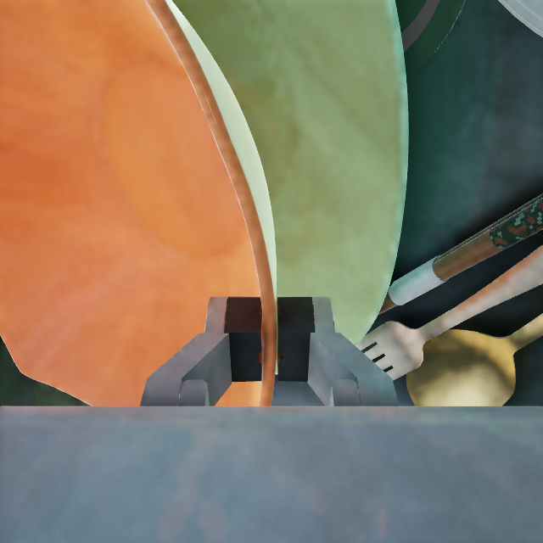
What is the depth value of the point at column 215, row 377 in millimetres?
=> 135 millimetres
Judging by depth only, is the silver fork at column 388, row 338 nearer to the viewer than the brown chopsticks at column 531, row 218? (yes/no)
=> no
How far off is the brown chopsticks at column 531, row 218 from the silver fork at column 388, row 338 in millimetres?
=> 88 millimetres
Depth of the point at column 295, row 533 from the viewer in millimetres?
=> 84 millimetres
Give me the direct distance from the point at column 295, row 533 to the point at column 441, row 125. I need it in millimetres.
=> 142 millimetres
